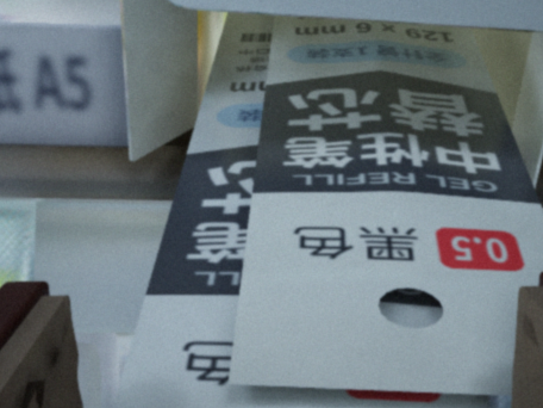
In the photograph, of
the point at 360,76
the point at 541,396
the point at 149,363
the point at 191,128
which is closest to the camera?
the point at 541,396

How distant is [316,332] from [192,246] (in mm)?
23

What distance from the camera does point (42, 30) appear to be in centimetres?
13.5

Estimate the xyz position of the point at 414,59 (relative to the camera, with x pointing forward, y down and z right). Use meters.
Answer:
(0.137, -0.023, 0.023)

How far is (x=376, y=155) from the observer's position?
0.109m

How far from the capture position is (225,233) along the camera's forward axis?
10.1cm

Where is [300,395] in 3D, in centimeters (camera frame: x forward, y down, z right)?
(7.9, 1.8, 0.3)

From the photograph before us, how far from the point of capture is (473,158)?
11.1cm

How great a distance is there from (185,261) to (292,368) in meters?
0.024

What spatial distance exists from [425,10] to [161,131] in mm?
56

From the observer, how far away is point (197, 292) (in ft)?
0.300

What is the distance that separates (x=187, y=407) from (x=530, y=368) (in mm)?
32

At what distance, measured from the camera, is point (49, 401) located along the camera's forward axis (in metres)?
0.061

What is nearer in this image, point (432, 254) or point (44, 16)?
point (432, 254)

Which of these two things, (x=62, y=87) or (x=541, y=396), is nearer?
(x=541, y=396)

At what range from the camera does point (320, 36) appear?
0.146 meters

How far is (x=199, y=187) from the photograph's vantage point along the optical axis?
0.110 metres

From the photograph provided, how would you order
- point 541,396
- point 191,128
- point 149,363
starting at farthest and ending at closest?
1. point 191,128
2. point 149,363
3. point 541,396

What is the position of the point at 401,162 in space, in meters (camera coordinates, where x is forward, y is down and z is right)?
(0.108, -0.005, 0.017)

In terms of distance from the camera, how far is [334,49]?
0.462ft

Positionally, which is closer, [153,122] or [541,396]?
[541,396]

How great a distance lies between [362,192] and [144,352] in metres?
0.034

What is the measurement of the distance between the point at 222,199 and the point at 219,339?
0.026 metres
